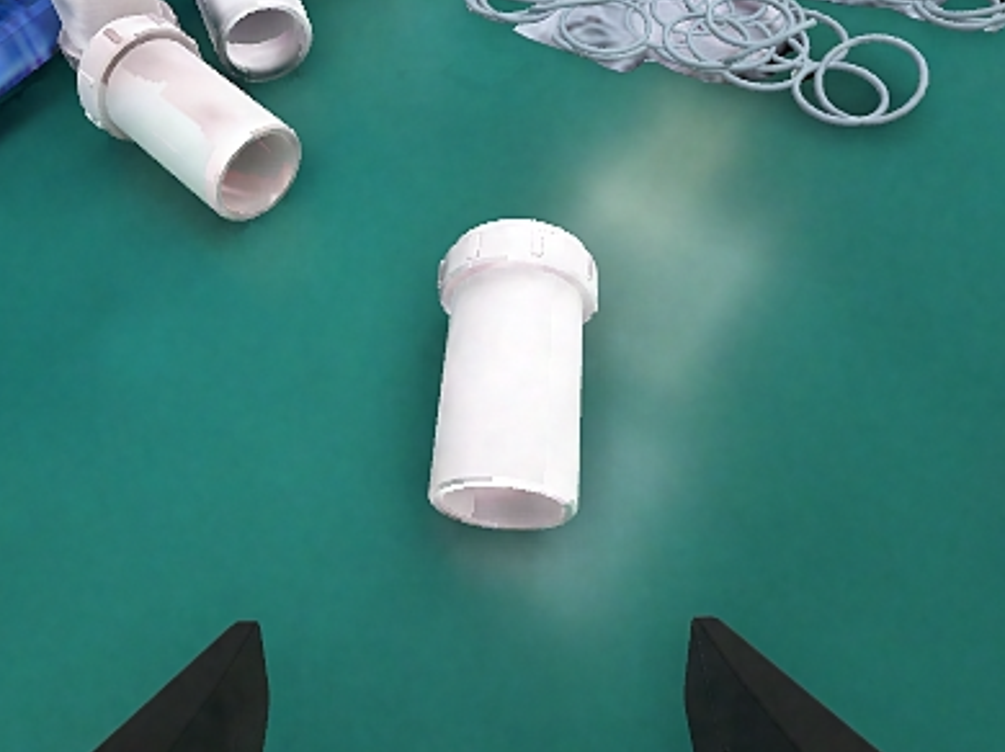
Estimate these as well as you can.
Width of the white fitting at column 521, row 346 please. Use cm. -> 2.3 cm
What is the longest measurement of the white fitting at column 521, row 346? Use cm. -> 5.5 cm
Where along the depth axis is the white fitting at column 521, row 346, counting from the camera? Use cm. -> 14.1 cm
